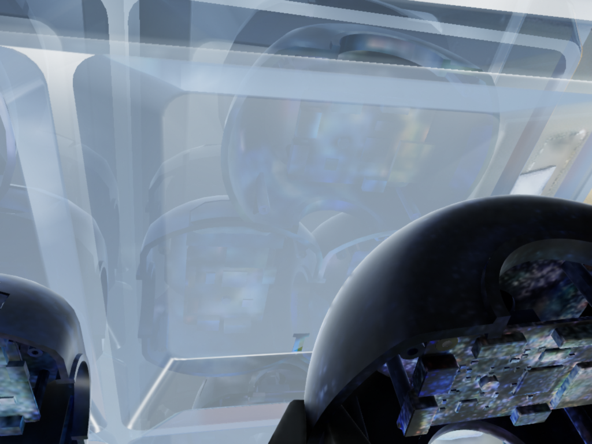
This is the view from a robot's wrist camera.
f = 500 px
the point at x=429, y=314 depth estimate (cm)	8.8
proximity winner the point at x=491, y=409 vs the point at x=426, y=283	point at x=426, y=283
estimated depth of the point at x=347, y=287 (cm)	11.3
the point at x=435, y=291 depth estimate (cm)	9.3
